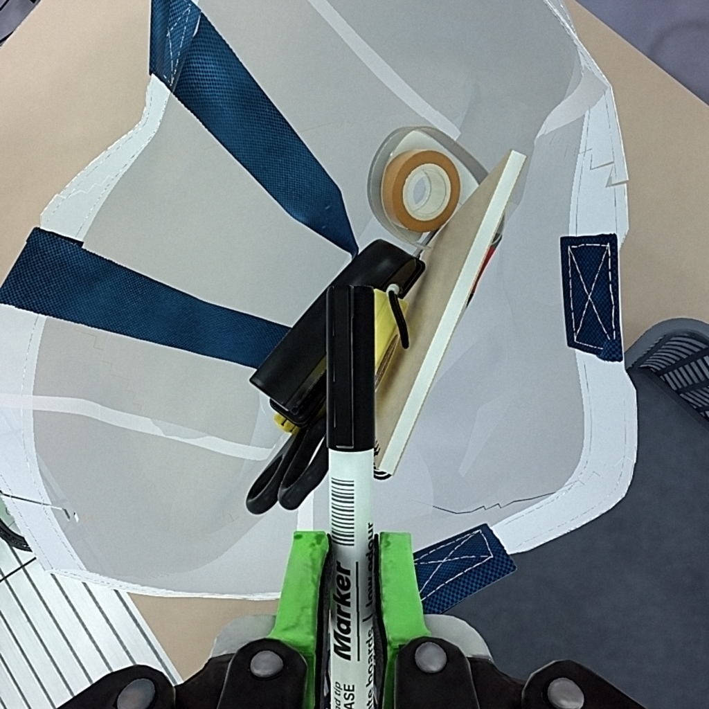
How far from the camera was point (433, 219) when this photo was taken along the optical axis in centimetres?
32.7

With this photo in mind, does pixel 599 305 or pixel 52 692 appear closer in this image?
pixel 599 305

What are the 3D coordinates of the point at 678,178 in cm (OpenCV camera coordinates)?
(23.5, -12.8, 38.2)

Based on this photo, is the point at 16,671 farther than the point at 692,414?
Yes

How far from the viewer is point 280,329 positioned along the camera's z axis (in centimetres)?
32.5

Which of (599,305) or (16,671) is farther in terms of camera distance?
(16,671)

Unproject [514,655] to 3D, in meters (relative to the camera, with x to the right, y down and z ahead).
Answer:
(0.115, 0.216, 0.378)

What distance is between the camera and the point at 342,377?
4.54 inches

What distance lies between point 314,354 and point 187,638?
31.2 centimetres

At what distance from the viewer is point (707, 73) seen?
120.2 centimetres

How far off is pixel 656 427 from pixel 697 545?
0.08m

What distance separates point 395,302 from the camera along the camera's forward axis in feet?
0.83

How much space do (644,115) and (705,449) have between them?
0.25m

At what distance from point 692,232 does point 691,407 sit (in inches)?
4.90

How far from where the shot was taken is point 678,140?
1.259 feet

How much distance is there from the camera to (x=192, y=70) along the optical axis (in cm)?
23.6

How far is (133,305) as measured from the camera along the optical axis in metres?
0.26
